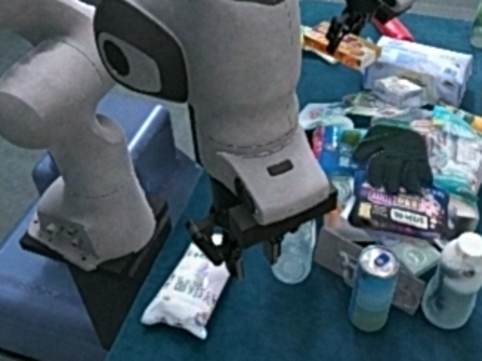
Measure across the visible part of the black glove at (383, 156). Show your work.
Actual size: about 13.2 cm
Edges: (351, 154), (428, 159)
Size in the image = sqrt((428 - 351)^2 + (159 - 154)^2) = 77 px
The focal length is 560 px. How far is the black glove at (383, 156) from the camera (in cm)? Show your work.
Distance from the camera = focal length * actual size / size in the image = 560 * 13.2 / 77 = 96.0 cm
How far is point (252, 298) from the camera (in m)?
0.907
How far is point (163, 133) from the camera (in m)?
1.234
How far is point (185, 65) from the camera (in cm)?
41.8
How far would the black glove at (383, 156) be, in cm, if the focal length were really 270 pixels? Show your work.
Distance from the camera = focal length * actual size / size in the image = 270 * 13.2 / 77 = 46.3 cm
